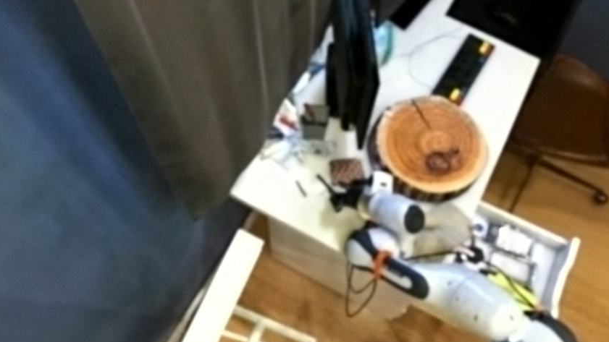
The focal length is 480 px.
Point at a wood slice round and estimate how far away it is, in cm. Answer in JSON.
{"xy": [406, 154], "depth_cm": 144.8}
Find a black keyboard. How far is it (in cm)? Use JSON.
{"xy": [466, 63], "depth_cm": 165.2}
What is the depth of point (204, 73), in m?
0.949
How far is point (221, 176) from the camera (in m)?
1.227
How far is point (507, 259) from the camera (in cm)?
151.3
